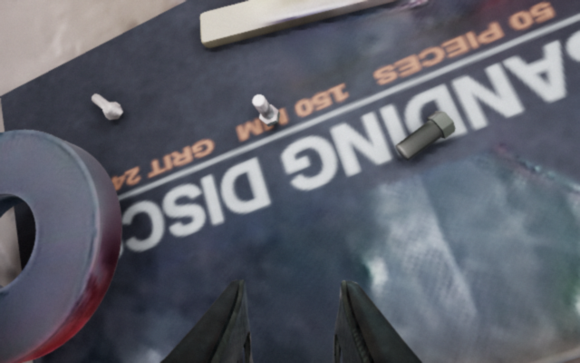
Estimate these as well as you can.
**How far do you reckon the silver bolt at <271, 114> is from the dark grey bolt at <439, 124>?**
7.4 cm

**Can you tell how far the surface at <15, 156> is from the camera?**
16.4 cm

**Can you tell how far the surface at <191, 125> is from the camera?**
19.7 cm

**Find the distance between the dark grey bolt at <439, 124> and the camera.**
15.8 cm

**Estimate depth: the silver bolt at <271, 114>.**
17.8 cm

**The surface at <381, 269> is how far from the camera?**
16.2 cm

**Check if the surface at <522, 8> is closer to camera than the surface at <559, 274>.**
no

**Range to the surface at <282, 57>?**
19.3 cm

